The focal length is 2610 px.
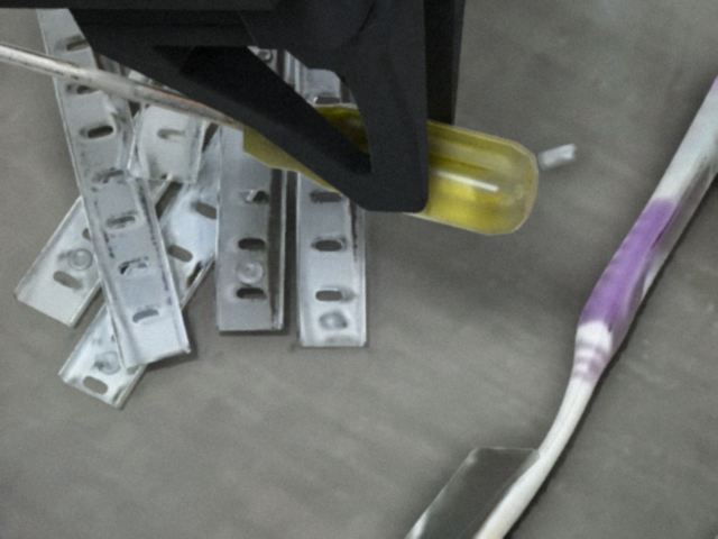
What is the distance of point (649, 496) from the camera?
0.593 meters

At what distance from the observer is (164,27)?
18.96 inches

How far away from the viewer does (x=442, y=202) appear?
53.5 cm

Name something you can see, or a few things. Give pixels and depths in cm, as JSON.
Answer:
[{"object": "long perforated strip", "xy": [261, 218], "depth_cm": 62.1}, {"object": "perforated white strip", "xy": [323, 325], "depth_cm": 61.2}, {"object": "small white cylinder", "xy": [570, 153], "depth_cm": 62.8}, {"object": "slotted grey strip", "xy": [177, 155], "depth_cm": 62.8}]

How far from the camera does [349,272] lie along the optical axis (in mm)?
618

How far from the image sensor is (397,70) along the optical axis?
477mm

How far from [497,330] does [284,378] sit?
5.1 centimetres

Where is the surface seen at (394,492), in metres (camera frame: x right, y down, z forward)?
(0.008, 0.051, 0.595)

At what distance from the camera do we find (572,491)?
59.4 centimetres

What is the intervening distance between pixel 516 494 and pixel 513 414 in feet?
0.086

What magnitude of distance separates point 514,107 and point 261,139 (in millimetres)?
111

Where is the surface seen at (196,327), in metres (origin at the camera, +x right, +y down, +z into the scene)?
(-0.038, 0.014, 0.615)

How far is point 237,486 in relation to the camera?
59.7 cm

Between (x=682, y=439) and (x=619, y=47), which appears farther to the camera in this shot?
(x=619, y=47)

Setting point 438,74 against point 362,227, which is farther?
point 362,227

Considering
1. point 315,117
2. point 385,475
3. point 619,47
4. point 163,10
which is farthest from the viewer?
point 619,47

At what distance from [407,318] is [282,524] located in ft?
0.193

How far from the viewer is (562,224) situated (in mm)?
624
